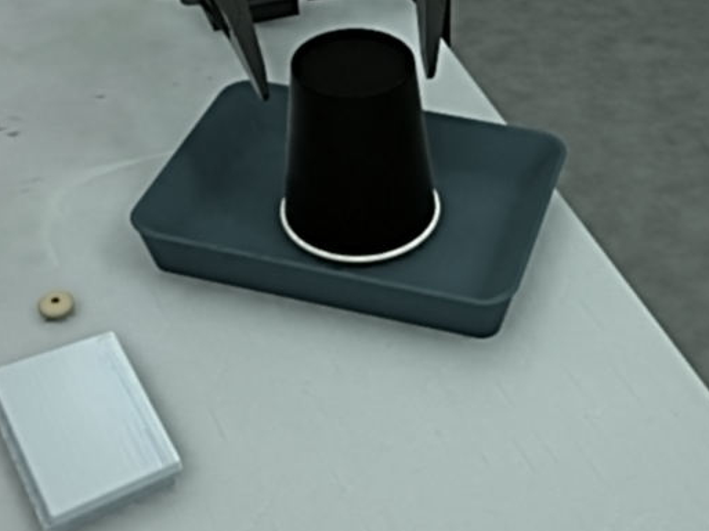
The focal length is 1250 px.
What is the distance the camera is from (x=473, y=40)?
7.210 feet

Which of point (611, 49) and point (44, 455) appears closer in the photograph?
point (44, 455)

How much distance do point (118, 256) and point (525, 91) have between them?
1464 millimetres

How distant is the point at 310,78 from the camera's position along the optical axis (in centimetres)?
63.5

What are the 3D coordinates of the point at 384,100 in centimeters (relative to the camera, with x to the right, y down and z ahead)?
(1.5, -8.1, 61.7)

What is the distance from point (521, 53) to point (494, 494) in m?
1.677

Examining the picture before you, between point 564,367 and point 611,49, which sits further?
point 611,49

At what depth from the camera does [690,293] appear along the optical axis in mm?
1706

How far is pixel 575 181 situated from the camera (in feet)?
6.222

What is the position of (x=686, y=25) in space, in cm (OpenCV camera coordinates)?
(60.0, -43.5, 221.7)

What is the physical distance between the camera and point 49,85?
83.0 cm

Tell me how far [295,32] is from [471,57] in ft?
4.357

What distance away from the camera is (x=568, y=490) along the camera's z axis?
0.572 meters

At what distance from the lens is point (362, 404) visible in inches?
24.26

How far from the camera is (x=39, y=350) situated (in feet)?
2.141

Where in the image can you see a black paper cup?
(369, 109)

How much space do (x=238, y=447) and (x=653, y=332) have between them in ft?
0.724

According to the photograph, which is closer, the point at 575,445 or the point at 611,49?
the point at 575,445
